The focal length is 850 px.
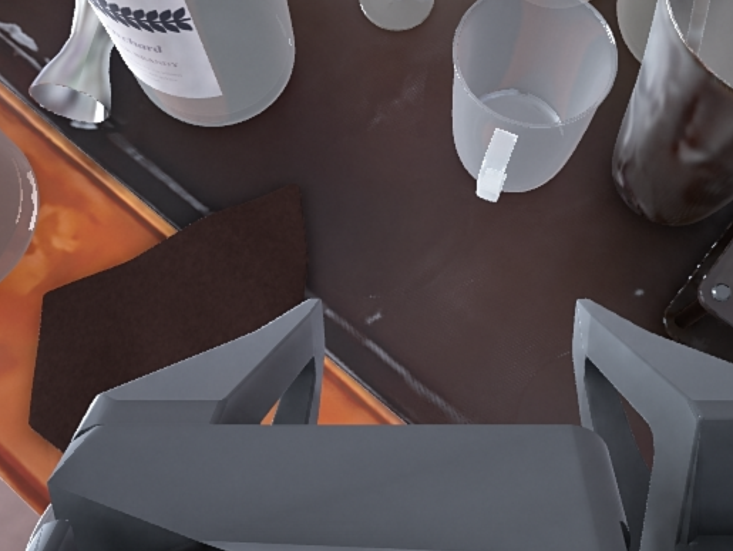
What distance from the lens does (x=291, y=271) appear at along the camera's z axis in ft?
1.384

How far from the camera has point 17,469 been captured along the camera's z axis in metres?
0.411

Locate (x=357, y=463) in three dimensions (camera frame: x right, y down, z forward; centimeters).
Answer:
(-0.1, 2.4, 10.9)

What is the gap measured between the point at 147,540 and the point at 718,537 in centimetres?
7.8

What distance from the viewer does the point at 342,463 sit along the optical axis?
0.109 meters

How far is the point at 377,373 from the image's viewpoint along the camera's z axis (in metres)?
0.410

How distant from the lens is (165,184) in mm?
442

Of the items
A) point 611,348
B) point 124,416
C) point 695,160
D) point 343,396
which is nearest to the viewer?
point 124,416

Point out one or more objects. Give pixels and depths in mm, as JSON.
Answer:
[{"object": "clear bottle", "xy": [194, 7], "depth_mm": 348}, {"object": "small clear cup", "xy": [517, 124], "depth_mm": 345}]

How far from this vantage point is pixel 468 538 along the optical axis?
97mm

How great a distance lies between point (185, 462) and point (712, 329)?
0.351 metres

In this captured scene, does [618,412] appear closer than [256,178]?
Yes

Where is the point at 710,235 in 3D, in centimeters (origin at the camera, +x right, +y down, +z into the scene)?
(17.7, -2.0, 42.5)

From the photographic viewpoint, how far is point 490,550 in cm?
9.5

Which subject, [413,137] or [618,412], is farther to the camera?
[413,137]

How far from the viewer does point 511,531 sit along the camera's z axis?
9.7 centimetres

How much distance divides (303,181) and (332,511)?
1.141 feet

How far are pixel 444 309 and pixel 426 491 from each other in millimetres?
317
